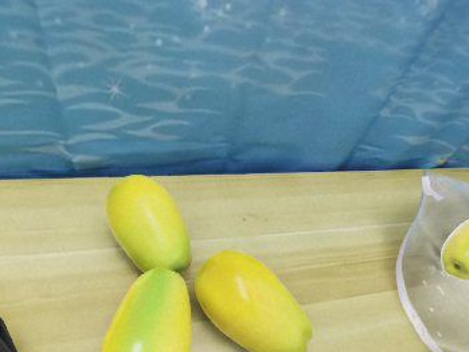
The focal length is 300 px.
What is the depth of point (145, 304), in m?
0.223
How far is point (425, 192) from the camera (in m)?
0.323
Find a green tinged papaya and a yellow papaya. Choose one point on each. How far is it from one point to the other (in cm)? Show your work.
Green tinged papaya: at (151, 317), depth ≈ 21.5 cm
Yellow papaya: at (152, 229), depth ≈ 27.1 cm
Gap in the image plane ≈ 6.2 cm
Depth gap = 27.1 − 21.5 = 5.6 cm
Distance = √(gap in the image plane² + depth gap²) = √(6.2² + 5.6²) = 8.4 cm
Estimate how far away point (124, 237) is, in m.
0.276
